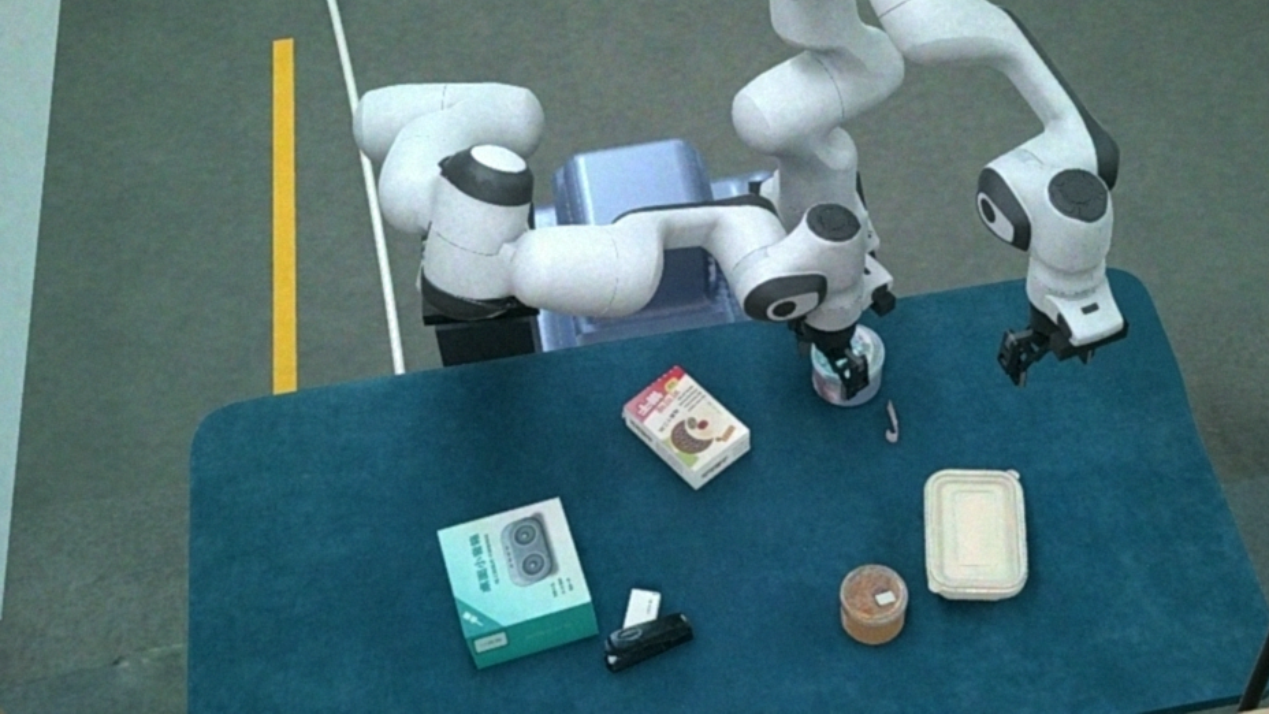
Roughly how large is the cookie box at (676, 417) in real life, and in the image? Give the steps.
Actual size ≈ 15.7 cm
Edges: (647, 389), (727, 465)
Apparent size = √((727 − 647)² + (465 − 389)²) = 110 px
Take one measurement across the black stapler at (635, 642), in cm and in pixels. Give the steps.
Actual size ≈ 11.8 cm
Edges: (604, 656), (689, 621)
Apparent size = √((689 − 604)² + (656 − 621)²) = 92 px
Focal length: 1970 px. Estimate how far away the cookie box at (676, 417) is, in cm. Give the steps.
Depth = focal length × actual size / apparent size = 1970 × 15.7 / 110 = 281.2 cm
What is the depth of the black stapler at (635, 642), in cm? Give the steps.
Depth = focal length × actual size / apparent size = 1970 × 11.8 / 92 = 252.7 cm
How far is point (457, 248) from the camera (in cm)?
233.3
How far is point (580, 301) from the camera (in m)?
2.338
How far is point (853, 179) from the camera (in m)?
2.781
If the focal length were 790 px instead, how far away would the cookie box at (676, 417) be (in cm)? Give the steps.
Depth = focal length × actual size / apparent size = 790 × 15.7 / 110 = 112.8 cm
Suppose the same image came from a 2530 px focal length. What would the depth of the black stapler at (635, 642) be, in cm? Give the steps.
Depth = focal length × actual size / apparent size = 2530 × 11.8 / 92 = 324.5 cm
